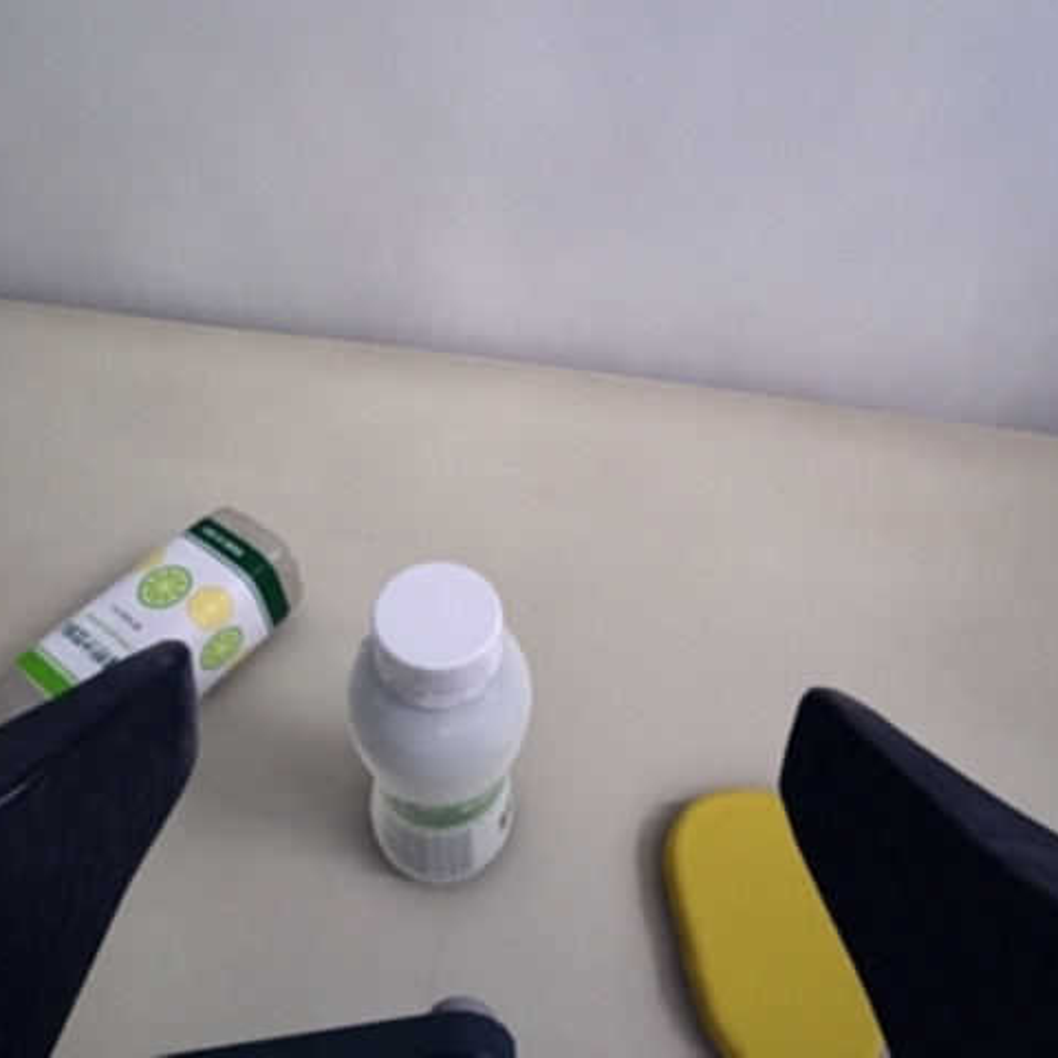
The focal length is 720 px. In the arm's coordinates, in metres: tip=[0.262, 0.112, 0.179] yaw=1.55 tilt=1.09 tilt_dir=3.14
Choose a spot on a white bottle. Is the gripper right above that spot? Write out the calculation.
White bottle: at (435, 838)
Where the gripper would land: (471, 972)
Error right in the picture ~ -0.018 m
Error up in the picture ~ 0.036 m
Picture right, in the arm's axes = (cos(yaw), sin(yaw)) = (cos(1.55), sin(1.55)) = (0.021, 1.000)
Picture up, in the arm's axes = (-sin(yaw), cos(yaw)) = (-1.000, 0.021)
Move = error right * picture right + error up * picture up = -0.018 * (0.021, 1.000) + 0.036 * (-1.000, 0.021) = (-0.036, -0.017) m
New position = tip + move = (0.262, 0.112) + (-0.036, -0.017) = (0.226, 0.095) m
Length of the move = sqrt((-0.036)**2 + (-0.017)**2) = 0.040 m
Lined up (within 0.02 m)? 0.040 >= 0.02, so no
